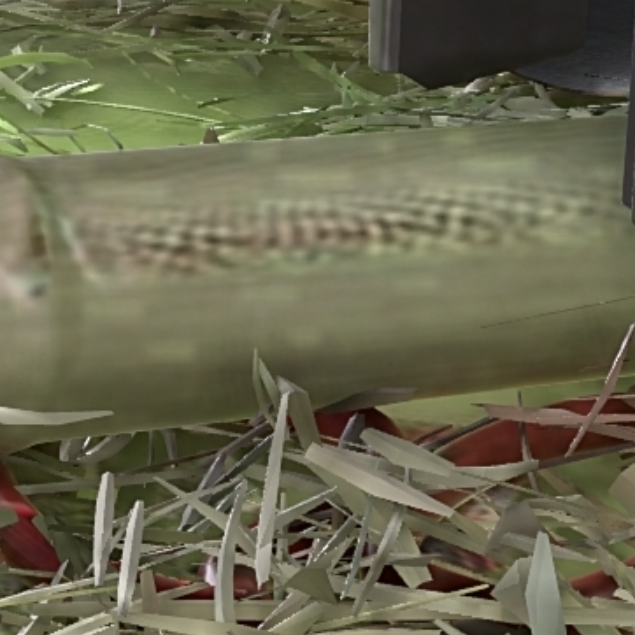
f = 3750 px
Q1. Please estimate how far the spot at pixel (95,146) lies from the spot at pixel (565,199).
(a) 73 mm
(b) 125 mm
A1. b

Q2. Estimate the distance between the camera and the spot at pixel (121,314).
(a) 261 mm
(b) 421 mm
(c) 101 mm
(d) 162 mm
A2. b

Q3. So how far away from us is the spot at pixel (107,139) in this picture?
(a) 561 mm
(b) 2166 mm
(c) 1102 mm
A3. a

